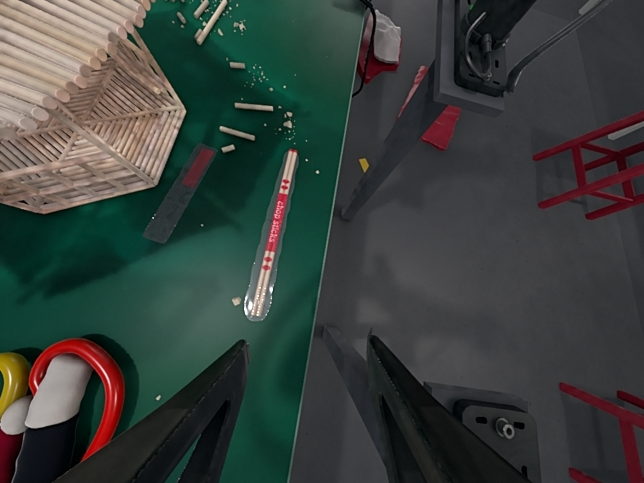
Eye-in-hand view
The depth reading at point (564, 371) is 959 millimeters.
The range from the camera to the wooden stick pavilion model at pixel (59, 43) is 78 millimeters.
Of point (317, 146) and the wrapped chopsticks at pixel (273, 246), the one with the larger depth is point (317, 146).
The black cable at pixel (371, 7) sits 285 millimeters from the camera.
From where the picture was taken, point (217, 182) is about 199 millimeters away.
